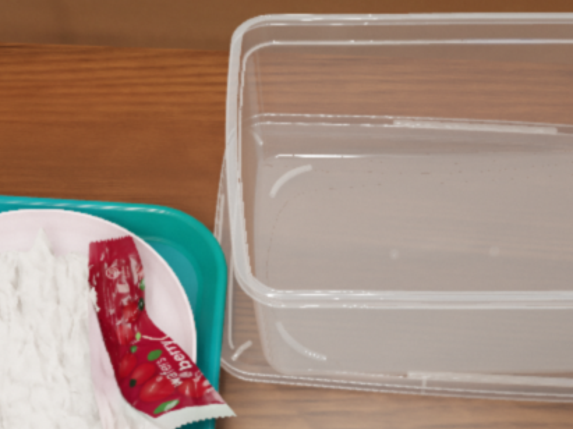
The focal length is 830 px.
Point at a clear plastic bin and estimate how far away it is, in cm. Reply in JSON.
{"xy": [410, 241], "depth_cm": 49.3}
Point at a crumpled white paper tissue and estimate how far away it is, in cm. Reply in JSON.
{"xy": [23, 353], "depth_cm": 42.7}
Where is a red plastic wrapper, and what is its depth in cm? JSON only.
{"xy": [133, 348], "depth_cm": 43.8}
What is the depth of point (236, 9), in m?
0.560
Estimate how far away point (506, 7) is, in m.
0.549
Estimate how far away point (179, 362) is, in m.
0.424
